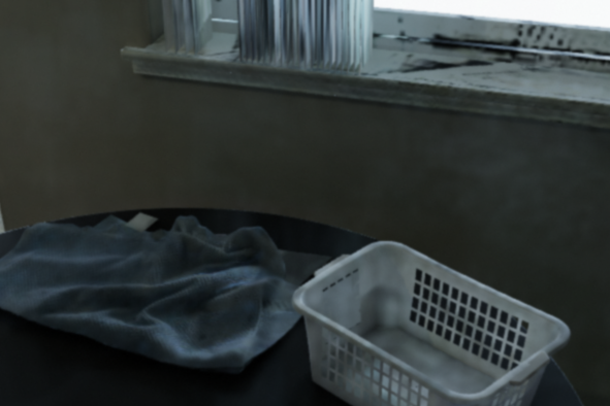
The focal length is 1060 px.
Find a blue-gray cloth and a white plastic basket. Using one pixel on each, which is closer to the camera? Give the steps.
Blue-gray cloth: pixel (227, 284), depth ~ 145.5 cm
White plastic basket: pixel (466, 387), depth ~ 129.9 cm
Depths: 129.9 < 145.5
Closer: white plastic basket
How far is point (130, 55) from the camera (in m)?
1.866
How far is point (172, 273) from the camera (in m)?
1.482
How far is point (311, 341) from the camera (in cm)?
128.7
